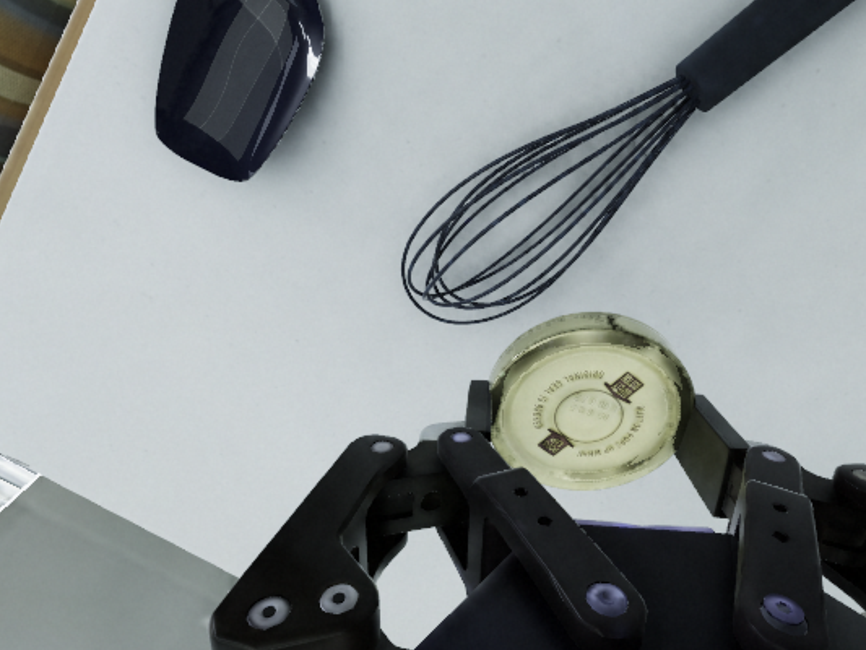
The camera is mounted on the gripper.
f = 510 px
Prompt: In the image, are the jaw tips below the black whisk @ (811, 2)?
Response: yes

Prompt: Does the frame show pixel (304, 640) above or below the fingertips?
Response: below

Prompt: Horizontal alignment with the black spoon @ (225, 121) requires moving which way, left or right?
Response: left

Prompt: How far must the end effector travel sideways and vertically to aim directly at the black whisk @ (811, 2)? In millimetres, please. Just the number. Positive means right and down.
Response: +77, -130

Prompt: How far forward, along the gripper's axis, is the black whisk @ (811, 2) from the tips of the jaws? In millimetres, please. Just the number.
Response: 44

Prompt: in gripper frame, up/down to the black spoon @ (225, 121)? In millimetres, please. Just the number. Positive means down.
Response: -96

